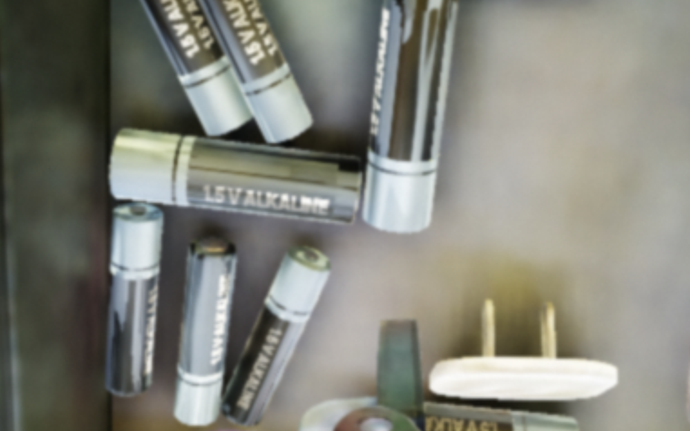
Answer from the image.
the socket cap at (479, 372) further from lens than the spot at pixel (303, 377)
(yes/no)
No.
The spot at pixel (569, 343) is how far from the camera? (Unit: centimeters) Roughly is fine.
21 cm, roughly.
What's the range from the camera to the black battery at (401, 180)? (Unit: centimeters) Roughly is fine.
I'd say 18 cm.
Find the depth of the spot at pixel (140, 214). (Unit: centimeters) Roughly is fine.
That's 19 cm.
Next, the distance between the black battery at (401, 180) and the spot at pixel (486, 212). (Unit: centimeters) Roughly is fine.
Best guess: 3 cm.
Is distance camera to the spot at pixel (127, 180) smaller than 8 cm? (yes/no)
No.
